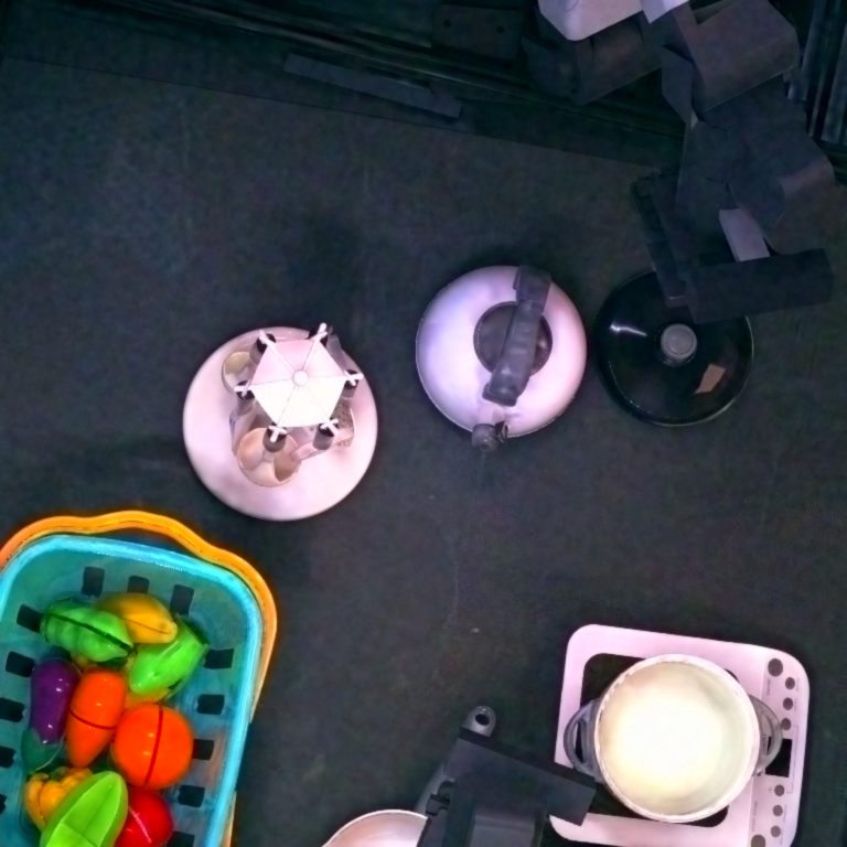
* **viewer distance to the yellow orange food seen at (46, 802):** 5.6 feet
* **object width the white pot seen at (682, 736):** 0.4 feet
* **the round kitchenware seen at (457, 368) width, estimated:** 0.4 feet
